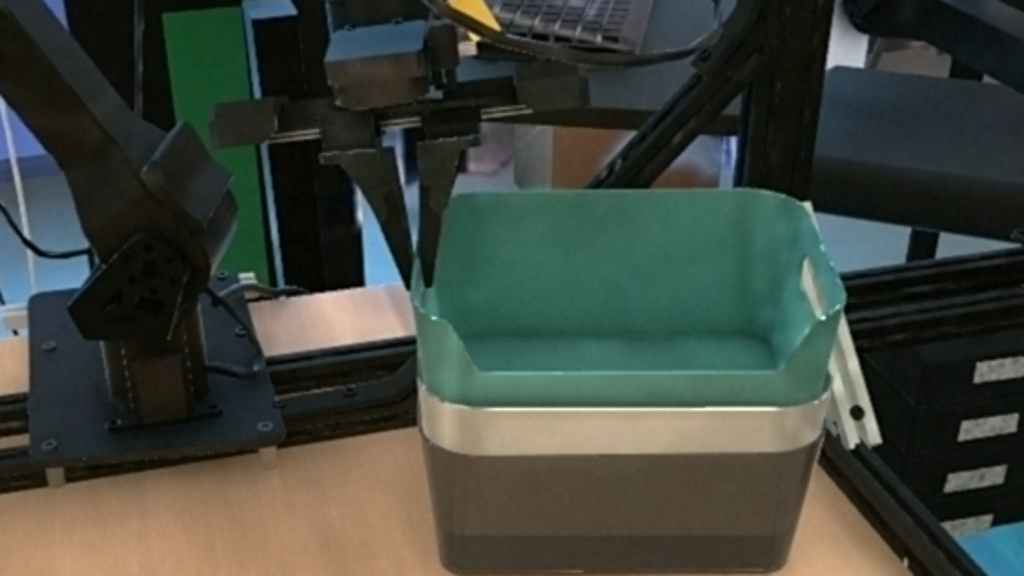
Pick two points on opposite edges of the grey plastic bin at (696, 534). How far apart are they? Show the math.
Real size: about 18.2 cm
Edge pixels: (428, 487), (805, 504)
Size in the image = sqrt((805 - 428)^2 + (504 - 487)^2) = 377 px
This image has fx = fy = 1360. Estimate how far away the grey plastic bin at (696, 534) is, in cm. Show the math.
Distance = focal length * real size / size in the image = 1360 * 18.2 / 377 = 65.7 cm
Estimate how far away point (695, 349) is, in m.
0.734
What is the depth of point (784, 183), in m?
0.782
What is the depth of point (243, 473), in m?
0.772
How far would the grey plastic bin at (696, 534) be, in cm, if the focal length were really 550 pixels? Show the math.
Distance = focal length * real size / size in the image = 550 * 18.2 / 377 = 26.6 cm
